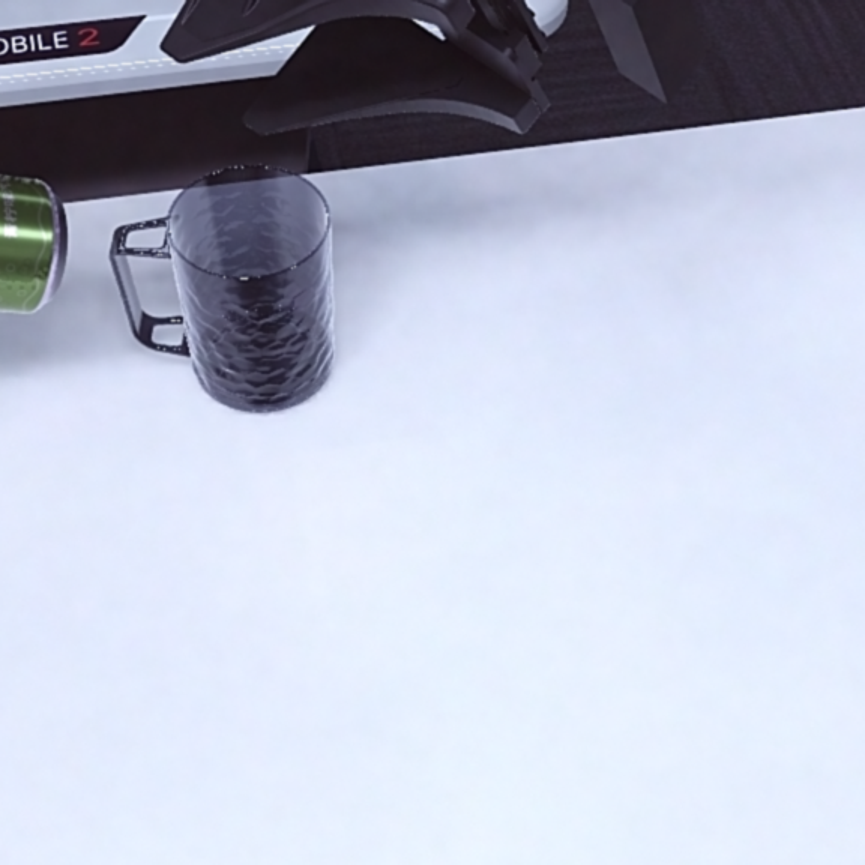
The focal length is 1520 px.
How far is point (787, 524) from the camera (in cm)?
73.1
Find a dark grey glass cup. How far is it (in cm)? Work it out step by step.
Location: (271, 266)
Edge pixels: (217, 169), (226, 406)
Size in the image = sqrt((226 - 217)**2 + (406 - 169)**2) = 237 px
Actual size ~ 11.7 cm
Distance = focal length * actual size / size in the image = 1520 * 11.7 / 237 = 75.0 cm
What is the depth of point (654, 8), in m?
0.542
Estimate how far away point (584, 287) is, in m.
0.825
